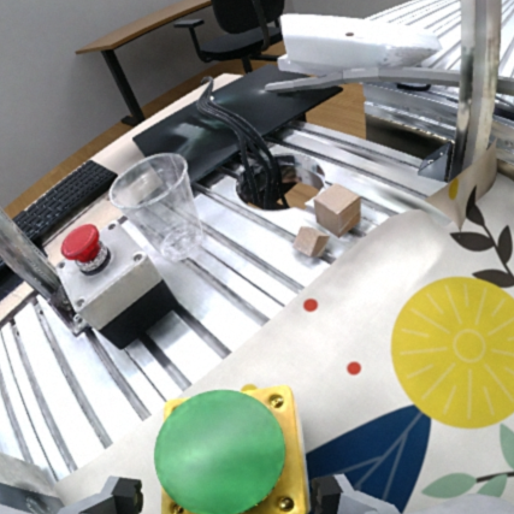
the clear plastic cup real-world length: 102 millimeters
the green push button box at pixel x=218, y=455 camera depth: 129 millimeters
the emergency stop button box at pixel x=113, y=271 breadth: 71 millimeters
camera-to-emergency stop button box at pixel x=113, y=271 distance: 259 millimeters
